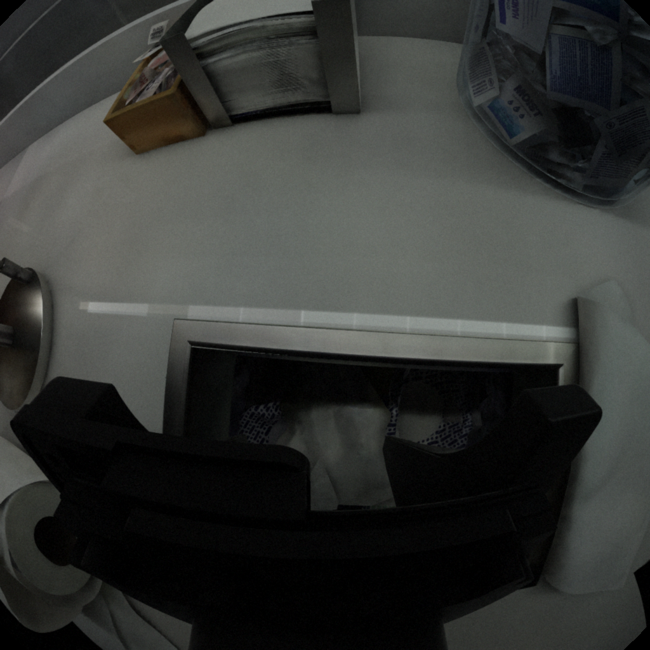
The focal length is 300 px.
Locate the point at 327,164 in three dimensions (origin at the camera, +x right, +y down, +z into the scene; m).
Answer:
(0.002, -0.122, 0.210)

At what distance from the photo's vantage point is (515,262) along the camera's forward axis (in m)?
0.178

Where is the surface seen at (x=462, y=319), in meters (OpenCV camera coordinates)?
(0.086, -0.003, 0.176)

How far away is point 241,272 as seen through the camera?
0.202 m

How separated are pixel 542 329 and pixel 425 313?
0.085 meters

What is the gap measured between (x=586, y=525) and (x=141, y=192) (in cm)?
44.7

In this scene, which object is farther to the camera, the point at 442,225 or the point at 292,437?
the point at 292,437

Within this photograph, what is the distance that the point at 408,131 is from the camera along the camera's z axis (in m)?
0.208

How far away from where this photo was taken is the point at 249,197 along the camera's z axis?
8.41 inches

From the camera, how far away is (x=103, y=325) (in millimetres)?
213

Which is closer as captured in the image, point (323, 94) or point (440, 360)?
point (440, 360)

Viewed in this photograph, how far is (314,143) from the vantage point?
0.709 ft

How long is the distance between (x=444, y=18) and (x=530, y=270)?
0.310 m

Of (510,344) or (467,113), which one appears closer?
(510,344)

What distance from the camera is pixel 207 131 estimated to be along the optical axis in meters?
0.238

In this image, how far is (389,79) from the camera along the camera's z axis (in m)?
0.224

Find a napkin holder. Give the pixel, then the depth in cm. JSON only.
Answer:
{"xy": [330, 27], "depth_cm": 13.3}

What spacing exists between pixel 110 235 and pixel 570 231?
39.9cm
